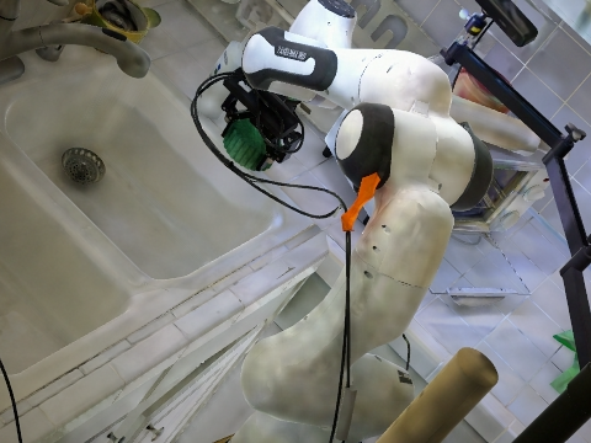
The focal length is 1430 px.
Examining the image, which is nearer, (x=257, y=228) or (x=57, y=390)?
(x=57, y=390)

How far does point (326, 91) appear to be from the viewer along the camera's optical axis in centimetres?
202.1

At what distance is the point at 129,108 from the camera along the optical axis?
103.49 inches

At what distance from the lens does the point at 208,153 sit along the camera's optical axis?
2572 millimetres

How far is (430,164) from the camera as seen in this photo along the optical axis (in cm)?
182.5

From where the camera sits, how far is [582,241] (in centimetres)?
211.1

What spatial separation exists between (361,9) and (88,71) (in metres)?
0.74

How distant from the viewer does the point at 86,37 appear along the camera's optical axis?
2.22 meters

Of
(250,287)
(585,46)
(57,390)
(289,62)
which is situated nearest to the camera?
(57,390)

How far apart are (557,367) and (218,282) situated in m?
0.72

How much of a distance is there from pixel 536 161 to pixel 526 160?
1.11 inches

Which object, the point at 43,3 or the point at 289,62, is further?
the point at 43,3

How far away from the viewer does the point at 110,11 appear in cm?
254.1

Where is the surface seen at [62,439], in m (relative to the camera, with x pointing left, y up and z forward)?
(0.334, -0.313, 2.046)

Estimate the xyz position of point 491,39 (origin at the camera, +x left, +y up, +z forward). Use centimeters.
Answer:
(-40.1, 37.1, 291.4)

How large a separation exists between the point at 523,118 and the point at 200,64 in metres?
0.71

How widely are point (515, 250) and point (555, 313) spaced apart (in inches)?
6.28

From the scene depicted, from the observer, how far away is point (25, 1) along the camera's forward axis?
2380mm

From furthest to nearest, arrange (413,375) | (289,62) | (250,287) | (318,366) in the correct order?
1. (413,375)
2. (250,287)
3. (289,62)
4. (318,366)

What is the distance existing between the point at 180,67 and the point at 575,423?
3.596 ft

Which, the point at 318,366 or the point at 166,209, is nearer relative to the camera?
the point at 318,366

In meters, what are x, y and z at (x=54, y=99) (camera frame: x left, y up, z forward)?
(0.416, 0.212, 2.471)

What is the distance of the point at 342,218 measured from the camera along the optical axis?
70.89 inches
